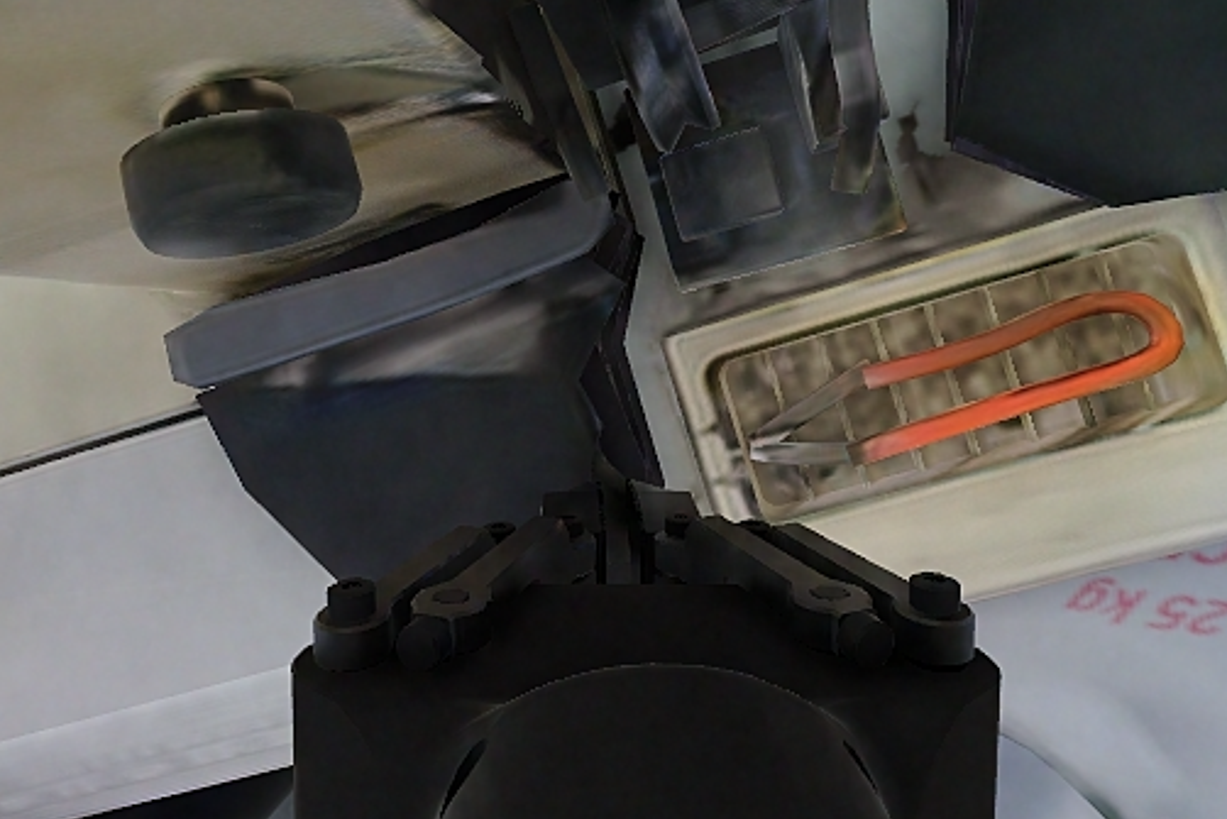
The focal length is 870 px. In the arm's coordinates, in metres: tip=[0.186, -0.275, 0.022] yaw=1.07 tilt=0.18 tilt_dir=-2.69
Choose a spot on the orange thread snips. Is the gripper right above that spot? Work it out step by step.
Orange thread snips: pixel (871, 375)
Where the gripper would land: (615, 483)
Error right in the image ~ 0.070 m
Error up in the image ~ 0.028 m
Image right, in the arm's axes = (cos(yaw), sin(yaw)) = (cos(1.07), sin(1.07)) = (0.480, 0.877)
Image up, in the arm's axes = (-sin(yaw), cos(yaw)) = (-0.877, 0.480)
Move = error right * image right + error up * image up = 0.070 * (0.480, 0.877) + 0.028 * (-0.877, 0.480) = (0.009, 0.075) m
Target = tip + move = (0.186, -0.275) + (0.009, 0.075) = (0.195, -0.200) m
Length of the move = sqrt(0.009**2 + 0.075**2) = 0.076 m
Lined up (within 0.02 m)? 0.076 >= 0.02, so no
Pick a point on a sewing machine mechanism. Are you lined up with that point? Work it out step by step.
Sewing machine mechanism: pixel (805, 135)
Where the gripper would land: (615, 483)
Error right in the image ~ 0.053 m
Error up in the image ~ 0.095 m
Image right, in the arm's axes = (cos(yaw), sin(yaw)) = (cos(1.07), sin(1.07)) = (0.480, 0.877)
Image up, in the arm's axes = (-sin(yaw), cos(yaw)) = (-0.877, 0.480)
Move = error right * image right + error up * image up = 0.053 * (0.480, 0.877) + 0.095 * (-0.877, 0.480) = (-0.058, 0.092) m
Target = tip + move = (0.186, -0.275) + (-0.058, 0.092) = (0.128, -0.183) m
Length of the move = sqrt((-0.058)**2 + 0.092**2) = 0.109 m
Lined up (within 0.02 m)? 0.109 >= 0.02, so no
